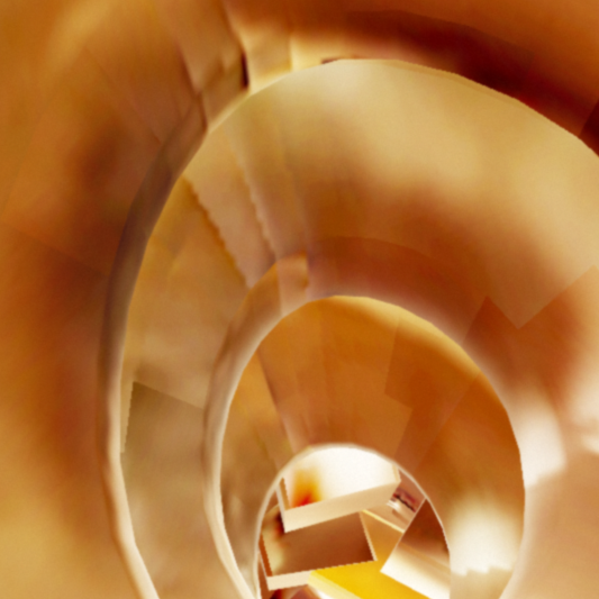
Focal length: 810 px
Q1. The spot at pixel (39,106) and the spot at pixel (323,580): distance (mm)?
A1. About 181mm.

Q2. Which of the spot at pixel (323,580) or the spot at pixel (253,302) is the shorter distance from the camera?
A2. The spot at pixel (253,302).

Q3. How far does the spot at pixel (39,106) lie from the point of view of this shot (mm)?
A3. About 50mm.

